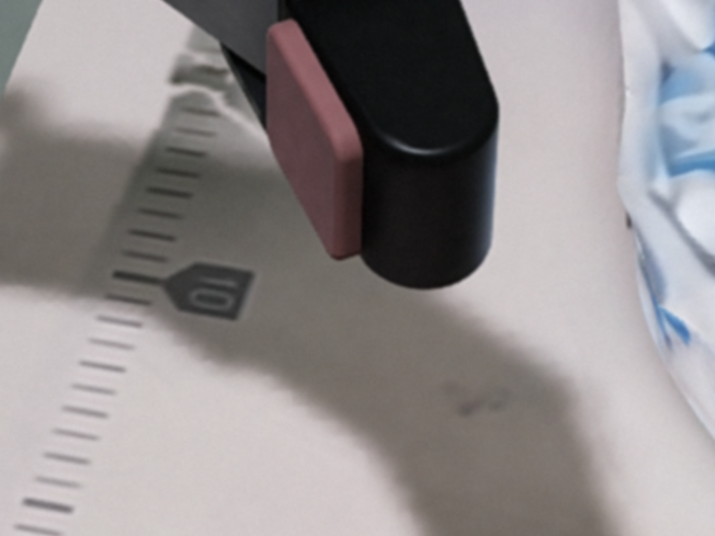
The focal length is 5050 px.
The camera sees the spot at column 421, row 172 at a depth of 54.4 cm.
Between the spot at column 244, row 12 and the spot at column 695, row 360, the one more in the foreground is the spot at column 244, row 12.
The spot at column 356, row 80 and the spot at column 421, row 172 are 1.3 cm apart.
